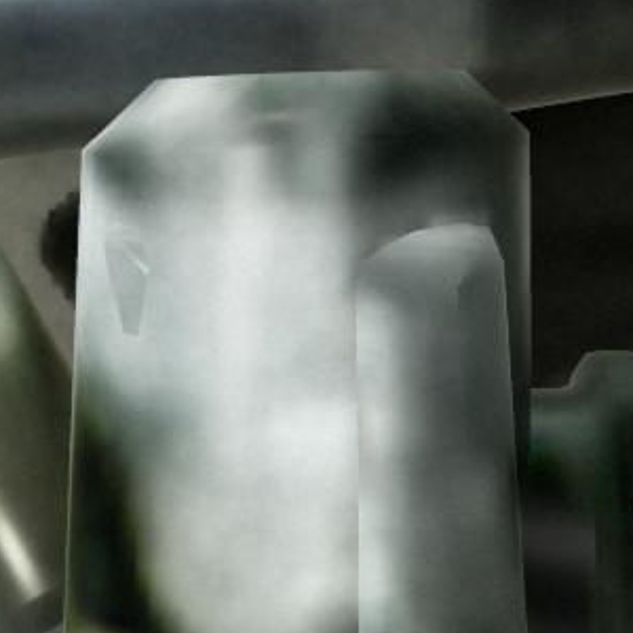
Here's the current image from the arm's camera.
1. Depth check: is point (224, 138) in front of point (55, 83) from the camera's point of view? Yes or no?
Yes.
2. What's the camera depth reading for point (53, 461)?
95 millimetres.
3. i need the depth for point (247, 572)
81 millimetres.
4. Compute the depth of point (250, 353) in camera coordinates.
78 millimetres.
